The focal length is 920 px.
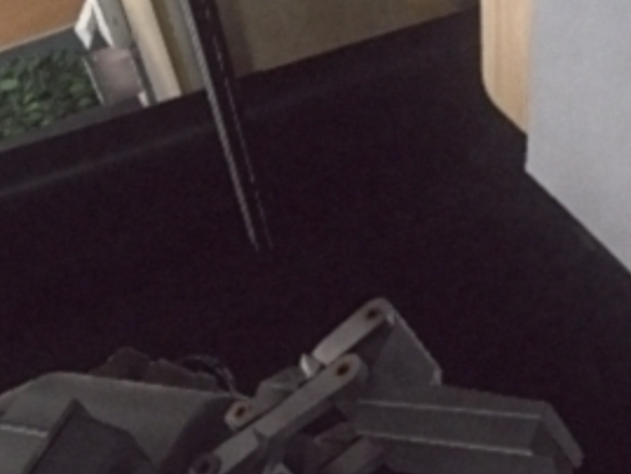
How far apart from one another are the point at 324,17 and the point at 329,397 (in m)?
1.676

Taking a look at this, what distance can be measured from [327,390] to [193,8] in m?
1.133

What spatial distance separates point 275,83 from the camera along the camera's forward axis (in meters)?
1.502

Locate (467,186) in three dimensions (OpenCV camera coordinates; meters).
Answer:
(0.278, -0.092, 1.672)

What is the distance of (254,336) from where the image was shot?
1988mm

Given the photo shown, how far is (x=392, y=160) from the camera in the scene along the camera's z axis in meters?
1.916

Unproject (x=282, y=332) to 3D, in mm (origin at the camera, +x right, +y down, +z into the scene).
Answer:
(-71, 208, 2009)

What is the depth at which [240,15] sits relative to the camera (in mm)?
1778

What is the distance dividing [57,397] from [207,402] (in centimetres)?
7.0

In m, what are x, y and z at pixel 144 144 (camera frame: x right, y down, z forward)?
(-0.272, -0.146, 1.509)

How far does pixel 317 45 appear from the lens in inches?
74.15

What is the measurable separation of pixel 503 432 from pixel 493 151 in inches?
59.55

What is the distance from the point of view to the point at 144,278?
1.827 m

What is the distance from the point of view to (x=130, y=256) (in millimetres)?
1784

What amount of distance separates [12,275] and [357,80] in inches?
27.34

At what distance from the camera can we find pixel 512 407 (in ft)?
0.698

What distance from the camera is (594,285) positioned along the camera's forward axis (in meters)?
1.986

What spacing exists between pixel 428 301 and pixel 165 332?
70.5cm
